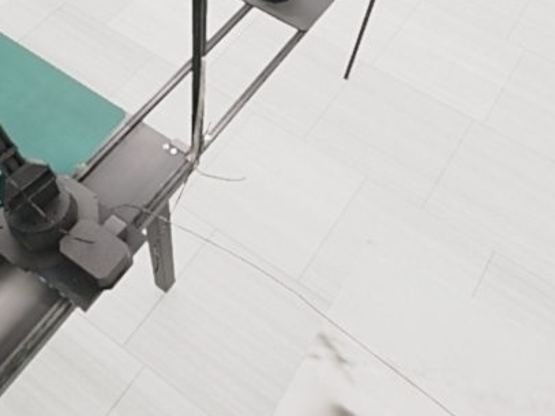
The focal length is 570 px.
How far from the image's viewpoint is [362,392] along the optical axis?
119.2 centimetres

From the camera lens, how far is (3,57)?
131.4 centimetres

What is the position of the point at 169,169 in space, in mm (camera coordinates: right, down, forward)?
(-236, -84, 1232)

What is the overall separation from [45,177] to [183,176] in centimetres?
31.5

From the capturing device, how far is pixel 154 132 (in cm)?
127.0

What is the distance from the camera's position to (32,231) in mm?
1006

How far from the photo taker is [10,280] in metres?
1.07

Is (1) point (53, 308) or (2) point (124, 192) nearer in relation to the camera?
(1) point (53, 308)

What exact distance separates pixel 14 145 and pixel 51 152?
0.30 metres

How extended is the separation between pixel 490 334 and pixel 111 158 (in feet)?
2.93

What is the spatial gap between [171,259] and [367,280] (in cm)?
62.8

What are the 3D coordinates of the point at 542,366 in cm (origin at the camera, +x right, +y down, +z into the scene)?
(54.0, 32.2, 126.8)

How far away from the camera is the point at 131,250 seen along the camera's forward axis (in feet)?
3.59

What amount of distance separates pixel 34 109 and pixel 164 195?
38.3 centimetres

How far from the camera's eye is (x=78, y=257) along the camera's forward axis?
1026mm

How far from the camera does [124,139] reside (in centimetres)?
125.2

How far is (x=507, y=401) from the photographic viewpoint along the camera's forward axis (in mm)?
1224

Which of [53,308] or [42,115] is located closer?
[53,308]

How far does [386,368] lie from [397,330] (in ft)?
0.28

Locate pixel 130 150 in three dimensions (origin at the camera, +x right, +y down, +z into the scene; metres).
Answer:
(-0.327, -0.127, 1.241)
